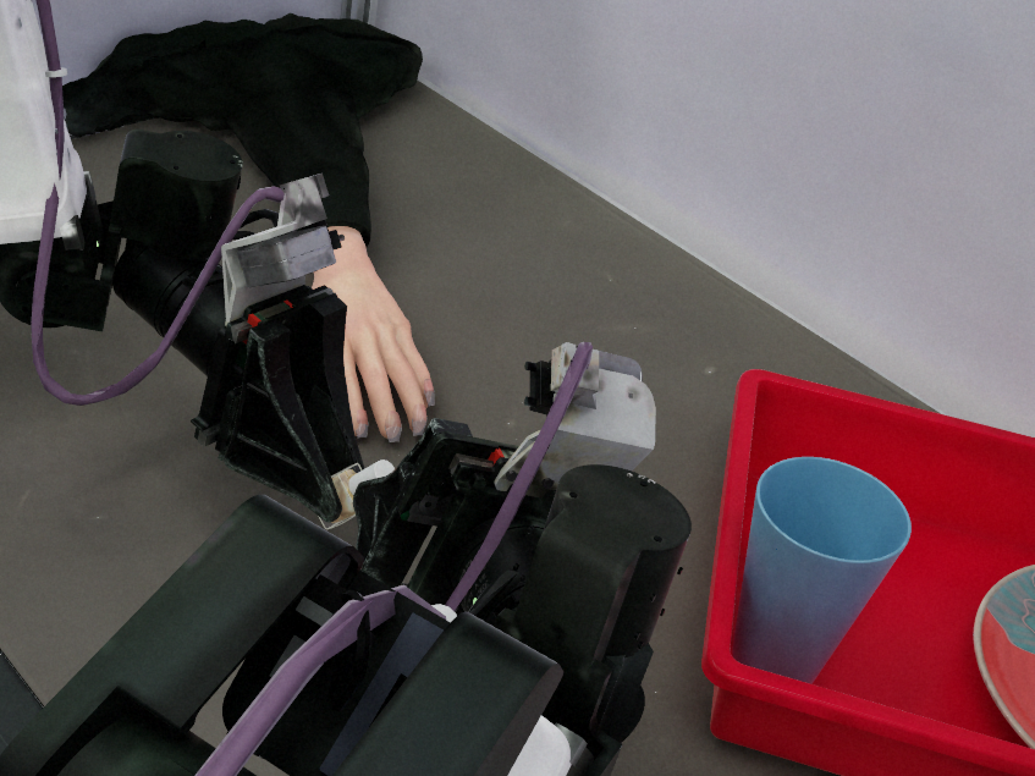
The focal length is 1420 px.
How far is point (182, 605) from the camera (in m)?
0.348
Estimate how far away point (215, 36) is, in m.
1.387
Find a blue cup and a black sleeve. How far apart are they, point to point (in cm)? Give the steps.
Blue cup: at (851, 533), depth ~ 86.2 cm
Black sleeve: at (356, 66), depth ~ 138.3 cm
Difference across the image ~ 49.2 cm
Depth difference = 138.3 - 86.2 = 52.1 cm
Total distance = sqrt(difference across the image**2 + depth difference**2) = sqrt(49.2**2 + 52.1**2) = 71.7 cm
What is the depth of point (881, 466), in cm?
100.7
